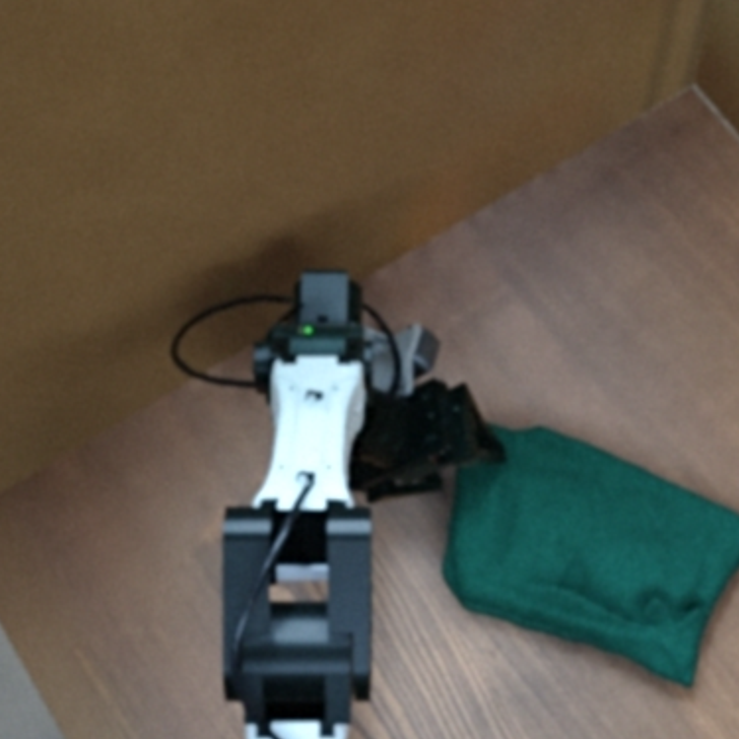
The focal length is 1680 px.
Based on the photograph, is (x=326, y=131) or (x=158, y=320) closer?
(x=326, y=131)

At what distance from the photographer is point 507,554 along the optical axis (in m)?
1.38

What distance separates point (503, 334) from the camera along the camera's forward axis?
151.9 centimetres

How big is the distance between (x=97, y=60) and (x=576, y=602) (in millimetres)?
587

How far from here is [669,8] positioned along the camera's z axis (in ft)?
4.83

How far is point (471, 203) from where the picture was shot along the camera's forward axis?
1.55 m

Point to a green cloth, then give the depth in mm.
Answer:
(615,529), 1378 mm

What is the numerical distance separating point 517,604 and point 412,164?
380 mm

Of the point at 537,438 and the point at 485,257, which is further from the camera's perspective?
the point at 485,257

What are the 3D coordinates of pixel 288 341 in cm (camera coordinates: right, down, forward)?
(-5.8, -2.0, 121.6)

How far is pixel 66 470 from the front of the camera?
4.834 feet

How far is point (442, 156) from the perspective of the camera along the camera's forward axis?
1.45 metres

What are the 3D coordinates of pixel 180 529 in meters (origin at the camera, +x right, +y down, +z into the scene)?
(-0.160, 0.135, 1.447)

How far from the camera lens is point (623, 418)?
147.9cm

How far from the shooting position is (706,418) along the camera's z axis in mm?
1477

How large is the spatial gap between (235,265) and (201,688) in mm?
347

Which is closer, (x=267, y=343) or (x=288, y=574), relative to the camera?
(x=288, y=574)

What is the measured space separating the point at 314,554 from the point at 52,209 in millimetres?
313
